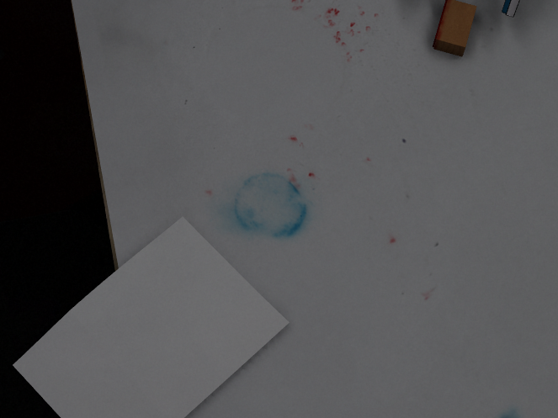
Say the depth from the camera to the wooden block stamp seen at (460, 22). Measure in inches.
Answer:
approximately 38.2 in
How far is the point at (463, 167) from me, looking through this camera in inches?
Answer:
approximately 37.3 in
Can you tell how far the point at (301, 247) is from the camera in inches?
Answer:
approximately 36.3 in
